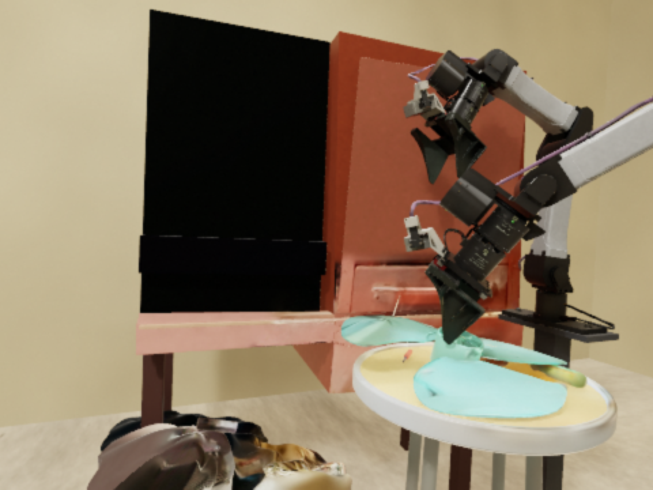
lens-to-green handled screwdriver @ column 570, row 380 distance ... 63.7 centimeters
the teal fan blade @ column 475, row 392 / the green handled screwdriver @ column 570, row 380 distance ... 19.7 centimeters
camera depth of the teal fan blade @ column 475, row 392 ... 55.5 centimeters
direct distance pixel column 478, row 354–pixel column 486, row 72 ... 55.6 centimeters
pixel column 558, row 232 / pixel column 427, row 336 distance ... 43.6 centimeters
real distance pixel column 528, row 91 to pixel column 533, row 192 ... 41.3 centimeters
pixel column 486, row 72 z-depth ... 83.0 centimeters
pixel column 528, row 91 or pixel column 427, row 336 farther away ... Pixel column 528, row 91
